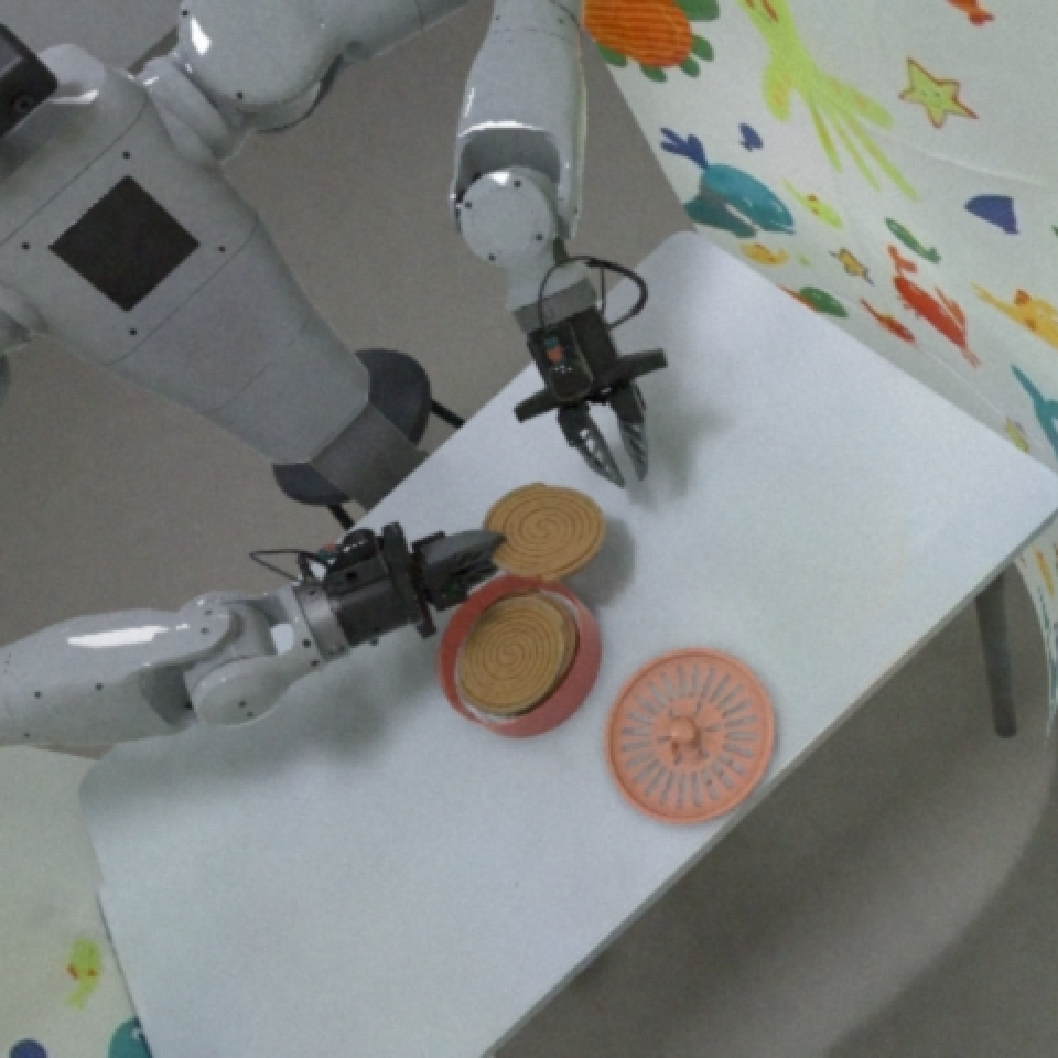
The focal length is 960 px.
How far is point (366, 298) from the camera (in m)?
2.53
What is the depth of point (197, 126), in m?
0.82
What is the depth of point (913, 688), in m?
1.58
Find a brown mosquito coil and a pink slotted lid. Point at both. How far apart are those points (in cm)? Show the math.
Brown mosquito coil: at (541, 512), depth ≈ 93.1 cm
Pink slotted lid: at (688, 746), depth ≈ 87.4 cm
Gap across the image ≈ 25.5 cm
Depth gap = 93.1 - 87.4 = 5.7 cm
Distance = √(gap across the image² + depth gap²) = √(25.5² + 5.7²) = 26.1 cm
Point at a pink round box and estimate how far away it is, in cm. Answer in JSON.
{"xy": [574, 691], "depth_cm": 91.1}
